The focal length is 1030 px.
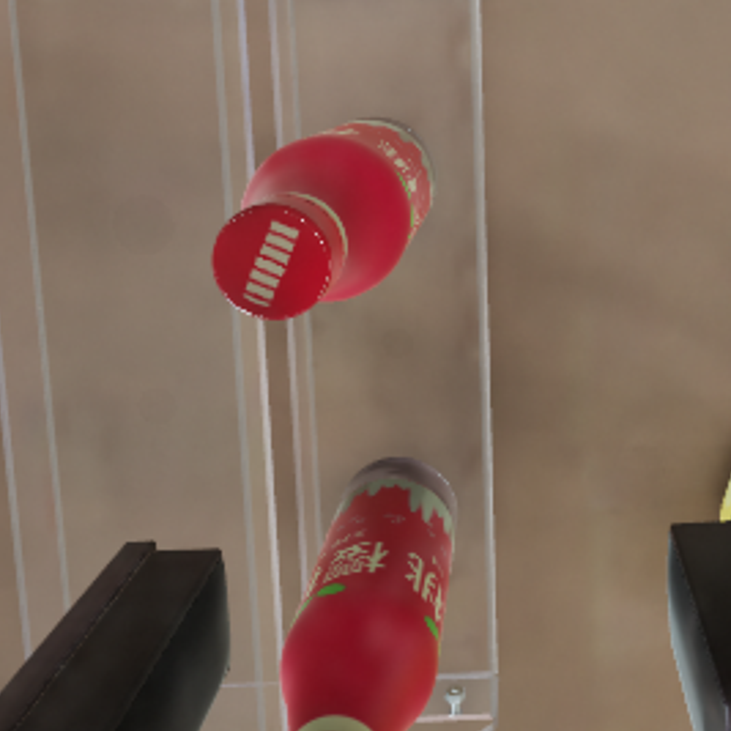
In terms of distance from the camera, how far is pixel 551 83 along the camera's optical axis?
0.400 meters

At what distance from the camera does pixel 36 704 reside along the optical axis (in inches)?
5.12

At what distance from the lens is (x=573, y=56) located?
396 millimetres

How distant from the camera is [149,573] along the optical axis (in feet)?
0.521

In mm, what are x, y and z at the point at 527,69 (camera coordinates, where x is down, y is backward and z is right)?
(-119, -400, 64)

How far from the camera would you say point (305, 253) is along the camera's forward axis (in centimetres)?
23.7

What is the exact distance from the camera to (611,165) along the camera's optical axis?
1.332ft

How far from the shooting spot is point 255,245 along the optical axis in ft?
0.783

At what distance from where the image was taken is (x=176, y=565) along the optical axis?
0.526 feet

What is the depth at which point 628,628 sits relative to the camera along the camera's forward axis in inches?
18.16
